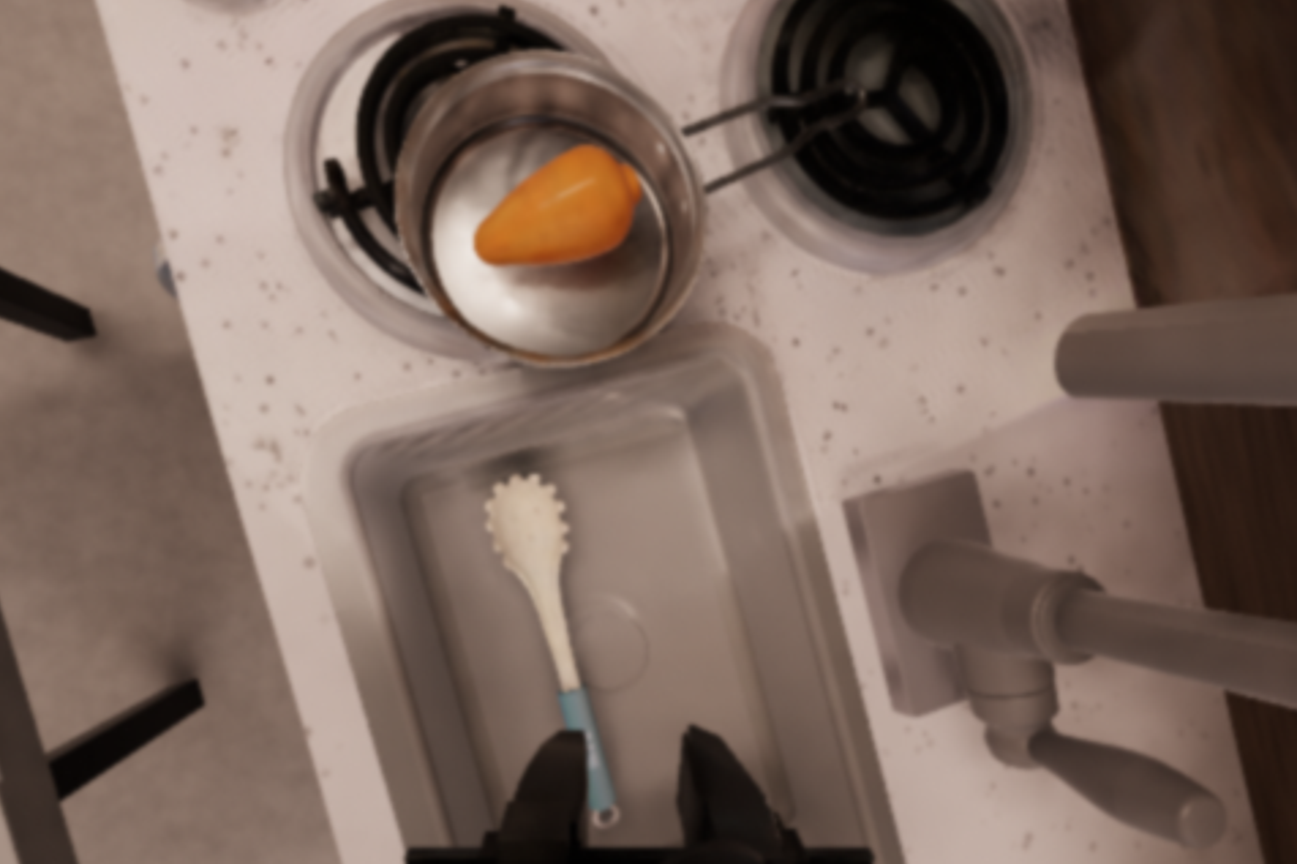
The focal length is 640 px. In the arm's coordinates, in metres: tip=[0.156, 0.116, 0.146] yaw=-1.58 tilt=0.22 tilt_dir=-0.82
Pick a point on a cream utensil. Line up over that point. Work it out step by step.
Cream utensil: at (516, 508)
Going straight down, the gripper lands at: (579, 648)
Offset right in the image ≈ -0.031 m
Offset up in the image ≈ 0.069 m
Image right, in the arm's axes = (cos(yaw), sin(yaw)) = (cos(-1.58), sin(-1.58)) = (-0.009, -1.000)
Image up, in the arm's axes = (-sin(yaw), cos(yaw)) = (1.000, -0.009)
Move = offset right × image right + offset up × image up = -0.031 × (-0.009, -1.000) + 0.069 × (1.000, -0.009) = (0.069, 0.030) m
Target = tip + move = (0.156, 0.116) + (0.069, 0.030) = (0.225, 0.146) m
Distance to move = √(0.069² + 0.030²) = 0.075 m
Lined up to begin with (within 0.02 m)? 0.075 ≥ 0.02, so no
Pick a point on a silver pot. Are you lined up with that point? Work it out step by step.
Silver pot: at (521, 312)
Going straight down, the gripper lands at: (579, 648)
Offset right in the image ≈ -0.030 m
Offset up in the image ≈ 0.138 m
Image right, in the arm's axes = (cos(yaw), sin(yaw)) = (cos(-1.58), sin(-1.58)) = (-0.009, -1.000)
Image up, in the arm's axes = (-sin(yaw), cos(yaw)) = (1.000, -0.009)
Move = offset right × image right + offset up × image up = -0.030 × (-0.009, -1.000) + 0.138 × (1.000, -0.009) = (0.138, 0.029) m
Target = tip + move = (0.156, 0.116) + (0.138, 0.029) = (0.294, 0.145) m
Distance to move = √(0.138² + 0.029²) = 0.141 m
Lined up (within 0.02 m)? 0.141 ≥ 0.02, so no
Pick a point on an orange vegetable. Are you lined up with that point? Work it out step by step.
Orange vegetable: at (600, 189)
Going straight down, the gripper lands at: (579, 648)
Offset right in the image ≈ -0.007 m (as if seen from straight overhead; perspective puts the point's pixel right of the landing spot)
Offset up in the image ≈ 0.167 m
Image right, in the arm's axes = (cos(yaw), sin(yaw)) = (cos(-1.58), sin(-1.58)) = (-0.009, -1.000)
Image up, in the arm's axes = (-sin(yaw), cos(yaw)) = (1.000, -0.009)
Move = offset right × image right + offset up × image up = -0.007 × (-0.009, -1.000) + 0.167 × (1.000, -0.009) = (0.167, 0.005) m
Target = tip + move = (0.156, 0.116) + (0.167, 0.005) = (0.323, 0.121) m
Distance to move = √(0.167² + 0.005²) = 0.167 m
Lined up (within 0.02 m)? 0.167 ≥ 0.02, so no
